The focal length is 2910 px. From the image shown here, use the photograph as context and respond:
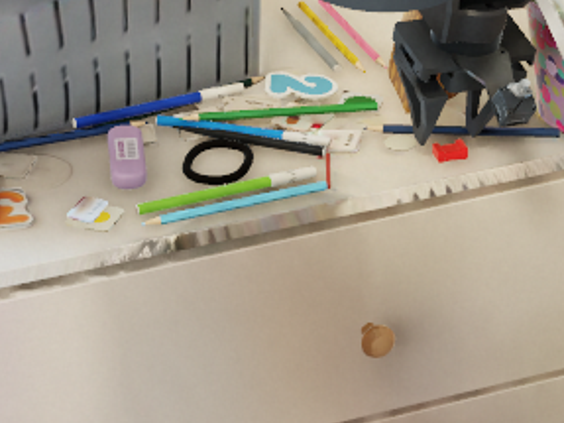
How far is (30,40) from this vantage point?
2.398 m

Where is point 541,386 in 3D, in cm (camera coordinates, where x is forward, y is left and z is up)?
(251.6, -22.4, -15.1)

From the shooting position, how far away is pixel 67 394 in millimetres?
2330

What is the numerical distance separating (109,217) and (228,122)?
17.9cm

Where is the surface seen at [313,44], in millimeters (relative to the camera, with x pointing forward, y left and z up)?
(2573, -28, 148)

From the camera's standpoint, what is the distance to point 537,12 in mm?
2380

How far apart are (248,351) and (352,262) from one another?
112mm

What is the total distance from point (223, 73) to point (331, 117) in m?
0.107

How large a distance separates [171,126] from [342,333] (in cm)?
22.7

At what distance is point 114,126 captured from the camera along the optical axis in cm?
242.2

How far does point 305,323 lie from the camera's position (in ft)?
7.832

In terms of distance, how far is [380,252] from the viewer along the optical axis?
2383 mm

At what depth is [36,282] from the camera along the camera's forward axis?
228.9cm

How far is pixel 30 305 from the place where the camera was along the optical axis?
89.68 inches
